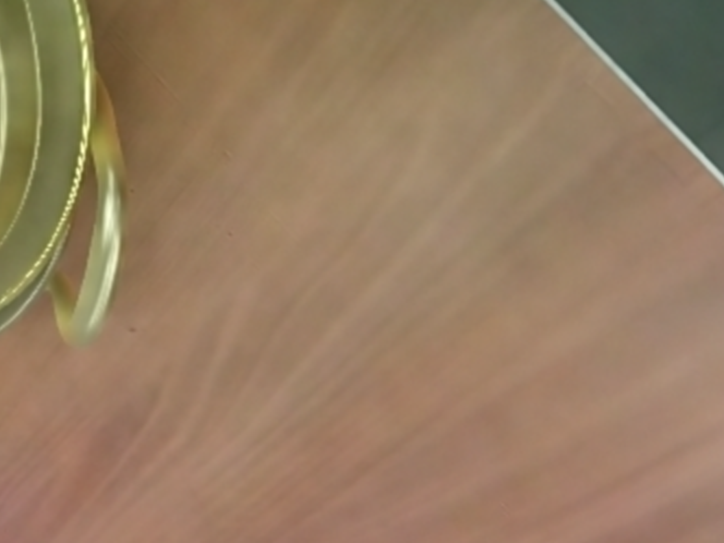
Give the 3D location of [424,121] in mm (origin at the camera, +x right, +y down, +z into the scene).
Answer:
(17, -46, 229)

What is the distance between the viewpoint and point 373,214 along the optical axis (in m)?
0.24

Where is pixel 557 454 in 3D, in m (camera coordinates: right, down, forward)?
(0.073, 0.072, 0.294)

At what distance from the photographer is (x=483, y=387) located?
279 mm

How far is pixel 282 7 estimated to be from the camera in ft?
0.70

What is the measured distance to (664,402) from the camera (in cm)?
28.1

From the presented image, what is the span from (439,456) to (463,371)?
0.143 feet

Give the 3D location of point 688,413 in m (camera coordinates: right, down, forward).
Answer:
(0.113, 0.052, 0.283)

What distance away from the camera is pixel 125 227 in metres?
0.15

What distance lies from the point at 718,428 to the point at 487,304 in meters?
0.10

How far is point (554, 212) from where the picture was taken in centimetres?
24.4

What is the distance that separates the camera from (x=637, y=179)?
0.785ft

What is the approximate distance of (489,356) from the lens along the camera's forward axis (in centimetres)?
27.2

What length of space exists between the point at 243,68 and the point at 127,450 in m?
0.18

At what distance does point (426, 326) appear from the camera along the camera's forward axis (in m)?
0.27

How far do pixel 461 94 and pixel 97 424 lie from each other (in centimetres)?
19.9
